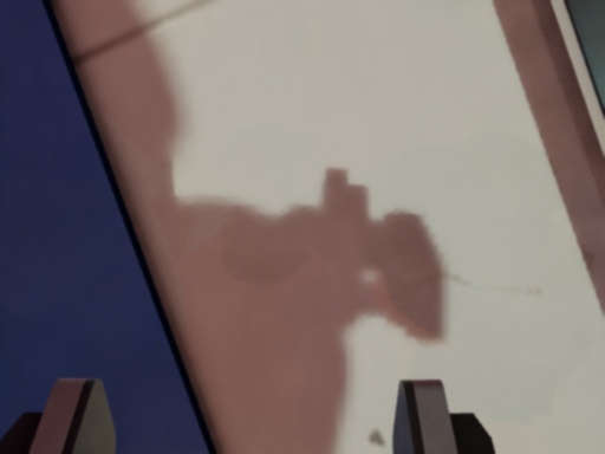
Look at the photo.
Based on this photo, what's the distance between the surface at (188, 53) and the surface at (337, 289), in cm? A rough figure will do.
10 cm

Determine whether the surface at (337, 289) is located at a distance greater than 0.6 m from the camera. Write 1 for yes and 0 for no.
0

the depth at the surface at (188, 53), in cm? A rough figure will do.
25 cm

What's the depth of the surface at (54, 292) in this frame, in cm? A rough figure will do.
28 cm

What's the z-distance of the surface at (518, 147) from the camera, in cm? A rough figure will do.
23 cm

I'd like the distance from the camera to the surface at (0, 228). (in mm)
281 mm

